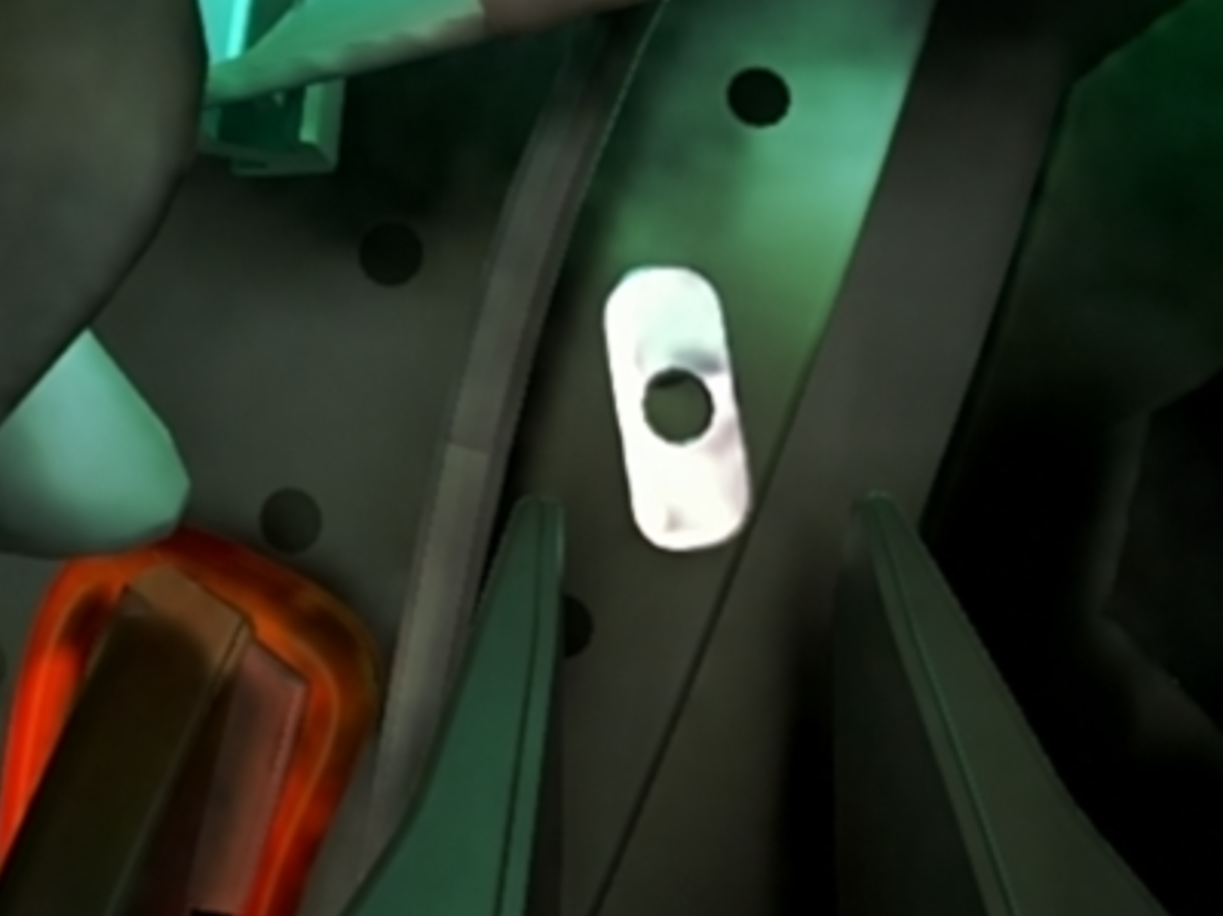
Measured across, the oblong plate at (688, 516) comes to 1 centimeter.
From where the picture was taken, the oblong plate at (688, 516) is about 9 centimeters away.
